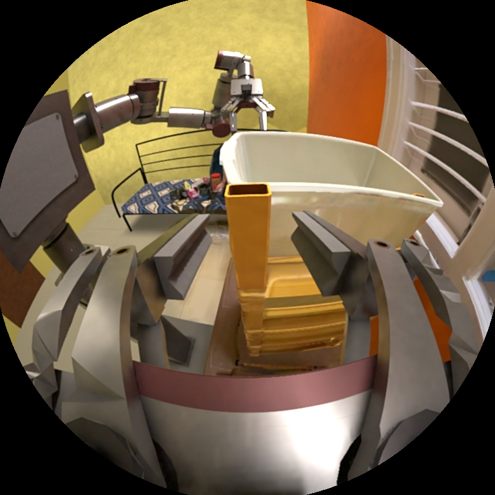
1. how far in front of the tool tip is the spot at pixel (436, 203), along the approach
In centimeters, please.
4.8 cm
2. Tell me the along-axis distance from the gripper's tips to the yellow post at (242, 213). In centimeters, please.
1.5 cm
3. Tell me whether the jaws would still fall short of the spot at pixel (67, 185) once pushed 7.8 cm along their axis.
Yes
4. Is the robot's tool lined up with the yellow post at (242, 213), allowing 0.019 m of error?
Yes
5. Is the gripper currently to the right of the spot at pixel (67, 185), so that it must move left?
Yes
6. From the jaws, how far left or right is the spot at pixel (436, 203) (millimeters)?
280 mm to the right
